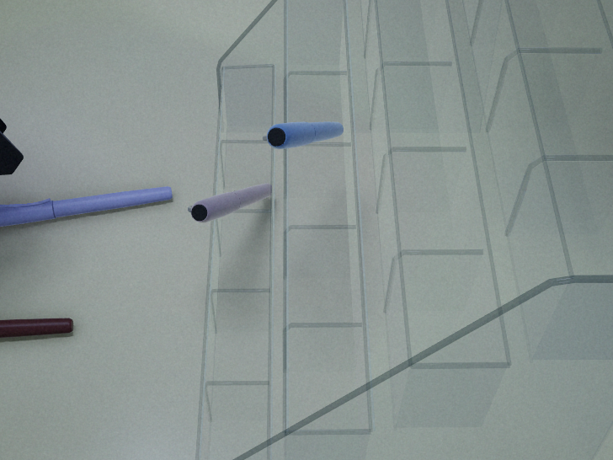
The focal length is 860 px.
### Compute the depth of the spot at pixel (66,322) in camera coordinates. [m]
0.565

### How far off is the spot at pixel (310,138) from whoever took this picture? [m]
0.489

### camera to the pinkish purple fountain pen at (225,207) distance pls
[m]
0.519

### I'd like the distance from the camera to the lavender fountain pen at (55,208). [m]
0.620

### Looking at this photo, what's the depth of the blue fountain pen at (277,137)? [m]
0.446

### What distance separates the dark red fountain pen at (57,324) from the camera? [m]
0.564

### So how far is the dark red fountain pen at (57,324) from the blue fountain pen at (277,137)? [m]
0.218

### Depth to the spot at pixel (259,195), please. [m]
0.592

